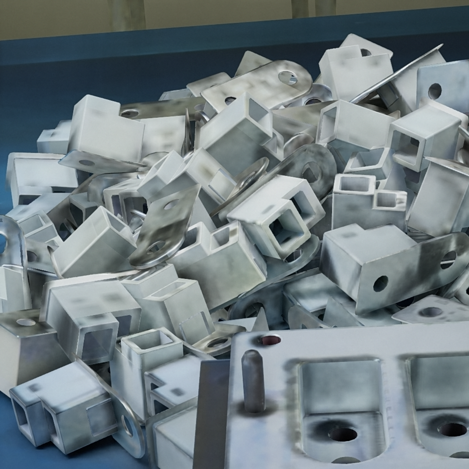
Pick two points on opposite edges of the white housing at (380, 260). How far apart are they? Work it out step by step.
Physical size ≈ 4.5 cm
Opposite edges: (328, 278), (463, 232)
Apparent size = √((463 − 328)² + (278 − 232)²) = 143 px
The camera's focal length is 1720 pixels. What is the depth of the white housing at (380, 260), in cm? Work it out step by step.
Depth = focal length × physical size / apparent size = 1720 × 4.5 / 143 = 54.1 cm
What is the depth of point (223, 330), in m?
0.535
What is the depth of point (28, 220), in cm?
60.4
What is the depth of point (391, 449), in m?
0.379
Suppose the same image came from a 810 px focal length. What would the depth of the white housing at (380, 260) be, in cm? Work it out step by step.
Depth = focal length × physical size / apparent size = 810 × 4.5 / 143 = 25.5 cm
